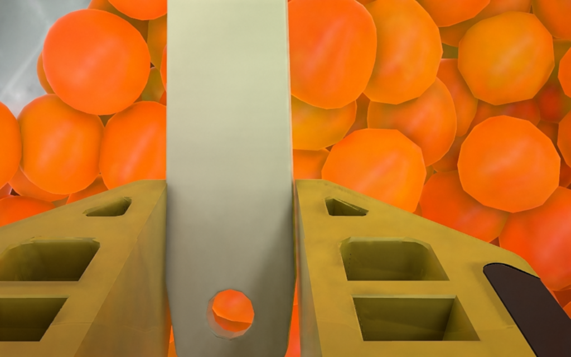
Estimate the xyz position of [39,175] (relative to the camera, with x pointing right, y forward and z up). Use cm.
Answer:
(-7.4, 19.9, 0.1)

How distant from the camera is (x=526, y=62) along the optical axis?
0.194 m

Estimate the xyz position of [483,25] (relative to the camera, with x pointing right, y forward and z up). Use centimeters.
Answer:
(6.0, 20.0, 4.6)

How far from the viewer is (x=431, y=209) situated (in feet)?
0.720

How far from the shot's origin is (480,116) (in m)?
0.213

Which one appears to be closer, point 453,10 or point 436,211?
point 453,10

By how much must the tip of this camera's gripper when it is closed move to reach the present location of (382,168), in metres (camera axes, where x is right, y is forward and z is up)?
(0.035, 0.076, 0.007)

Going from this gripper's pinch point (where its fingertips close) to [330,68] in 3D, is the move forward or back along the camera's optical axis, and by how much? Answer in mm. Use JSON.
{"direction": "forward", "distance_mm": 56}

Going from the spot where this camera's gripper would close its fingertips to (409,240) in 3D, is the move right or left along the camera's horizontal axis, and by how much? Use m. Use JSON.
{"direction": "right", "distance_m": 0.023}

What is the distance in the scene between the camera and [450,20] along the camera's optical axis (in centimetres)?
19.2

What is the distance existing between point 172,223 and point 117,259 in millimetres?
21

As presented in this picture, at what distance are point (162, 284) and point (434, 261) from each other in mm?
41

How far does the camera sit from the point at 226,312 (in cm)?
21.1

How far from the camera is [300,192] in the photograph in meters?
0.094

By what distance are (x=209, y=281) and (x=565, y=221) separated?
0.141 m

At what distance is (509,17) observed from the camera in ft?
0.652

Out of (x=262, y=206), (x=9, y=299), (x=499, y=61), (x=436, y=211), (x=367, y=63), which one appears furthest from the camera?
(x=436, y=211)

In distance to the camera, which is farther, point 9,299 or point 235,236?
point 235,236

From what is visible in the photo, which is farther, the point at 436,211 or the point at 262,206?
the point at 436,211

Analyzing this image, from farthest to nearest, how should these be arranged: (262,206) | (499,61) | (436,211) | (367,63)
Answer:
(436,211) > (499,61) > (367,63) > (262,206)

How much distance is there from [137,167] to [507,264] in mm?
144

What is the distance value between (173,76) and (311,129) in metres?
0.099

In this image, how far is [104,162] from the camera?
203 mm

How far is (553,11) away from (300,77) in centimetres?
8.8

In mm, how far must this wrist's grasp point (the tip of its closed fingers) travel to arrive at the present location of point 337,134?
96

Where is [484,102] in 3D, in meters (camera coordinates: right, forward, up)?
(0.064, 0.212, 0.024)

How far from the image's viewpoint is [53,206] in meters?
0.229
